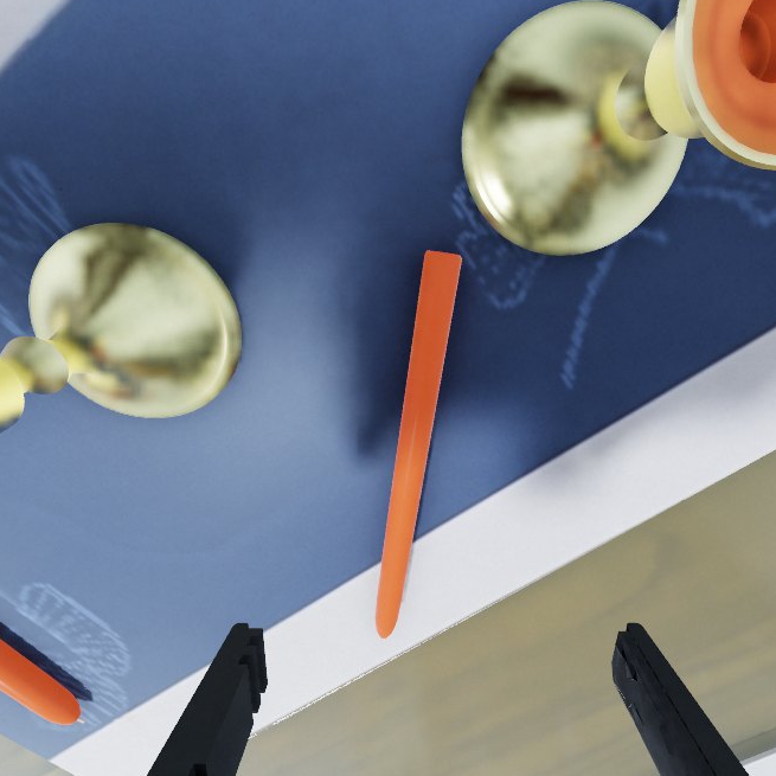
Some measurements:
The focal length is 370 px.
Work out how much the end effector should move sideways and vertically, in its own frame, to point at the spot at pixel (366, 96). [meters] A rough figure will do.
The in-plane displacement from the gripper axis to the spot at pixel (366, 96) amounts to 0.02 m to the left and 0.14 m up.
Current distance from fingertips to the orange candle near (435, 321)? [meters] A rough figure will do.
Measured at the fingertips, my distance to the orange candle near (435, 321) is 0.08 m.
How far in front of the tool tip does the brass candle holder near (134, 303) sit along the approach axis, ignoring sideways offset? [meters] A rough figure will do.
The axial distance from the jaws to the brass candle holder near (134, 303) is 0.04 m.
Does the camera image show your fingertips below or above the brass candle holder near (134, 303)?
The fingertips appear below the brass candle holder near (134, 303) in the camera image.
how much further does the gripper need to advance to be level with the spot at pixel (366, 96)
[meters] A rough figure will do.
The spot at pixel (366, 96) lies ahead of the gripper tips, along the gripper axis, by 0.05 m.
